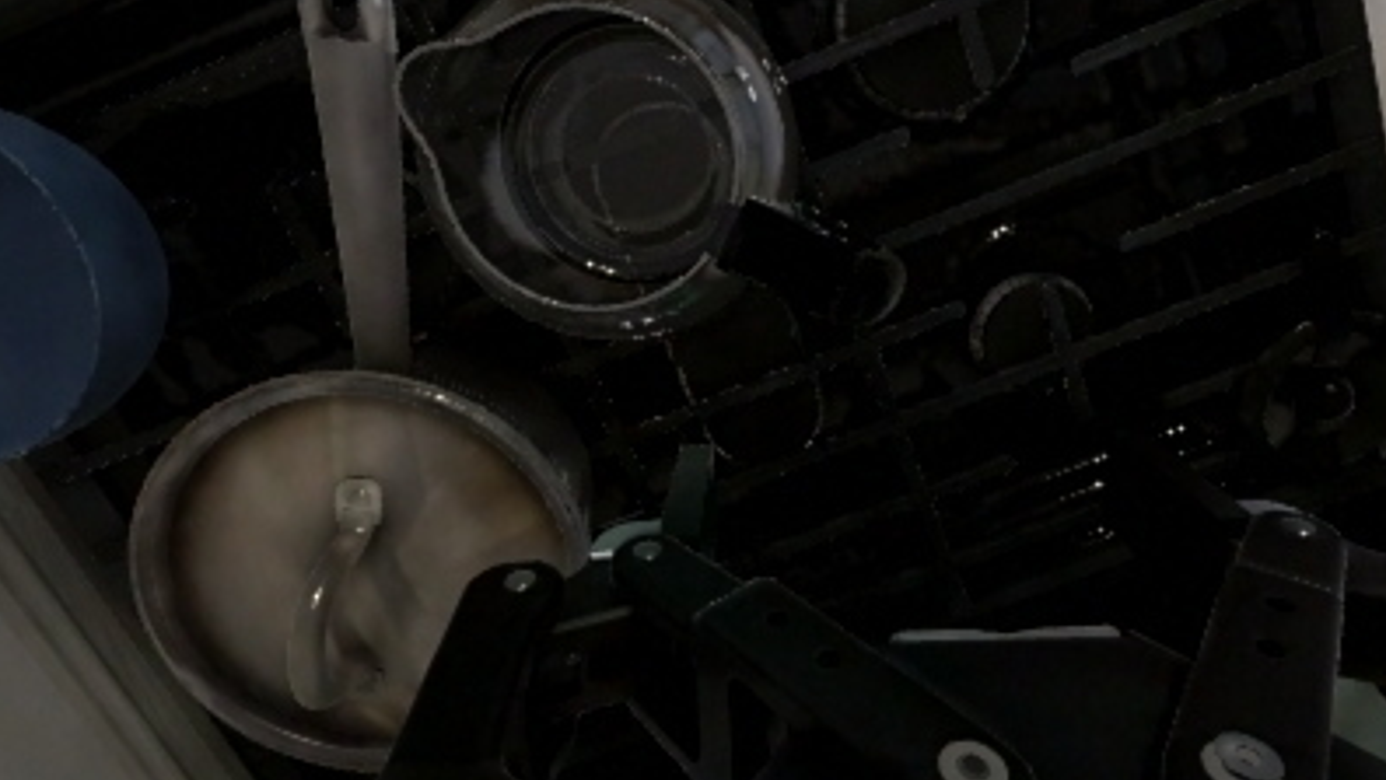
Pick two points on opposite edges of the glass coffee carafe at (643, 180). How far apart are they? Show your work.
Physical size ≈ 12.9 cm
Endpoints: (480, 282), (786, 92)
Size in the image = √((786 − 480)² + (282 − 92)²) = 360 px
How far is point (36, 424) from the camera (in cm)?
34.3
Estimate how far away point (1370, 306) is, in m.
0.402
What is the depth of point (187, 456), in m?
0.283
